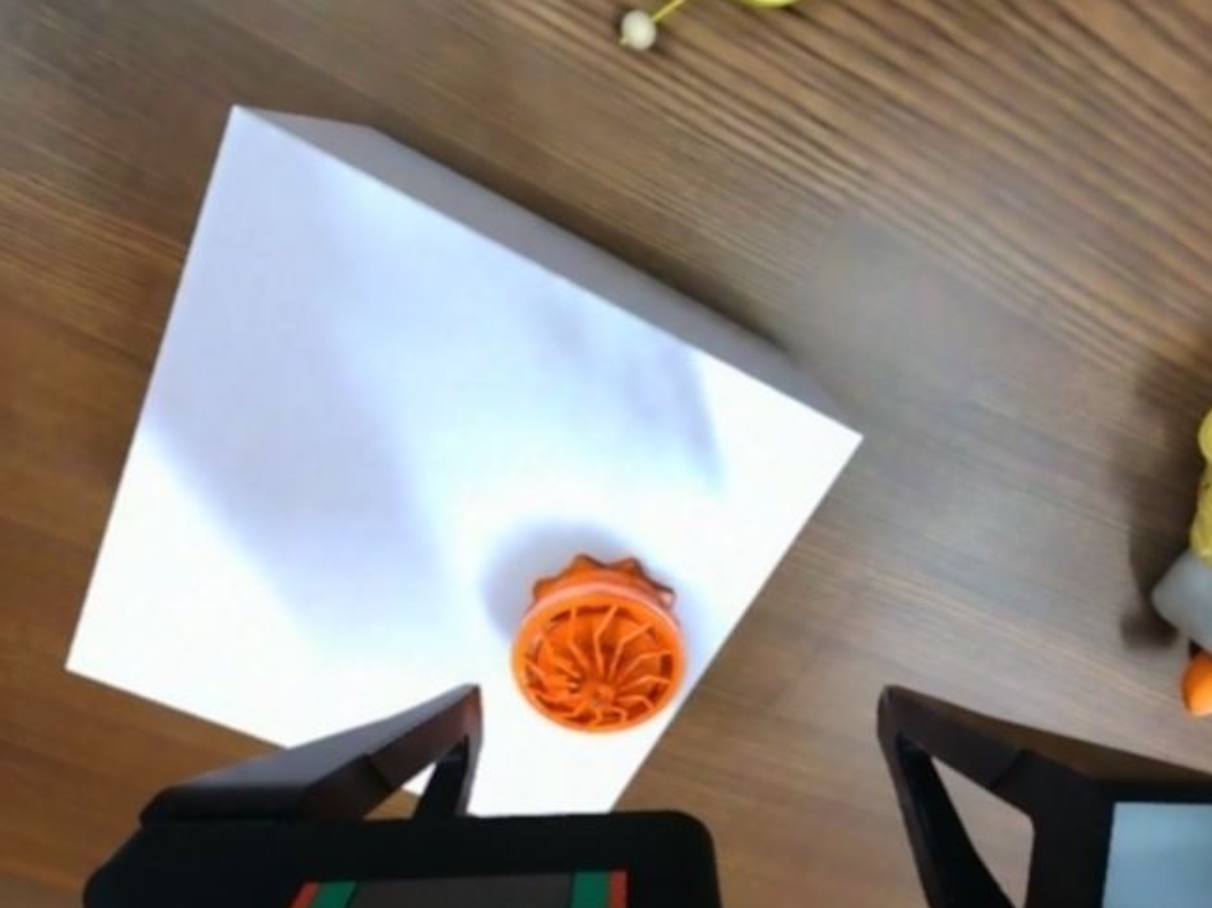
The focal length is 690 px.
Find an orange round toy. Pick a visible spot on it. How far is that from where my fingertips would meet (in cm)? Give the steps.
Where the fingertips would meet: at (680, 712), depth ≈ 16.3 cm
Orange round toy: at (570, 656), depth ≈ 20.2 cm
Forward = object depth - fingertip depth = 20.2 - 16.3 = 3.9 cm
Right of the fingertips ≈ -3.1 cm
Down from the fingertips ≈ -0.1 cm
Distance = √(forward² + right² + down²) = √(3.9² + (-3.1)² + (-0.1)²) = 5.0 cm
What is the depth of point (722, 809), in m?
0.384
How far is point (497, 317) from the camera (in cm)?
18.9
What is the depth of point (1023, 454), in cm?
31.2
